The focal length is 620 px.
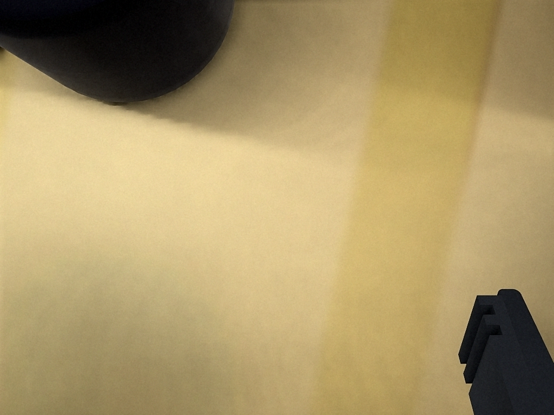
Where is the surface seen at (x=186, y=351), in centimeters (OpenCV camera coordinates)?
(-3.6, 5.8, 25.1)

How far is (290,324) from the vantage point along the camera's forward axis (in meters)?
0.251

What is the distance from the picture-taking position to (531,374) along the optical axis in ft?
0.295

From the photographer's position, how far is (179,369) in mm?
251

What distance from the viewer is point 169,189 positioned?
0.252m

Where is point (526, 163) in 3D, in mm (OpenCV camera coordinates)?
(101, -18, 253)

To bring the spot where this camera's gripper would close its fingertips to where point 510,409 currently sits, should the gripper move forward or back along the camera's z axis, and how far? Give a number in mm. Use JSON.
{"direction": "back", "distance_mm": 20}

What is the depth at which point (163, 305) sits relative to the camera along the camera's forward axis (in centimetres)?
25.1

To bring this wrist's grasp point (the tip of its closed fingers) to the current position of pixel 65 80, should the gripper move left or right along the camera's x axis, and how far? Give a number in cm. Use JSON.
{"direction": "left", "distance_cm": 6.5}

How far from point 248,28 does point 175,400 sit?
15.3cm

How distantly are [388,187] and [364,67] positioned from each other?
0.163 feet

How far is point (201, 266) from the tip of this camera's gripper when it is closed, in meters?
0.146

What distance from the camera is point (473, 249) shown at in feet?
0.827

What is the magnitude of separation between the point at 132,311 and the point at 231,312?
4.0 centimetres

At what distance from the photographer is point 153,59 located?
0.655 ft

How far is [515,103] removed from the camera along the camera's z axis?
0.253 m

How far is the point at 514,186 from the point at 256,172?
0.104 m

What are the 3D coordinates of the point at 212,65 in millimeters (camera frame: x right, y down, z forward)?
(-26, -58, 252)

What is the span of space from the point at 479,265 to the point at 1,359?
196 millimetres

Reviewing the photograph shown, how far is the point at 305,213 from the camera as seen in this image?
25.2 centimetres

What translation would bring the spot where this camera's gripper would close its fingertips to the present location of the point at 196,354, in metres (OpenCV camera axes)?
(-0.024, 0.039, 0.144)

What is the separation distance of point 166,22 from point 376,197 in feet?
0.373
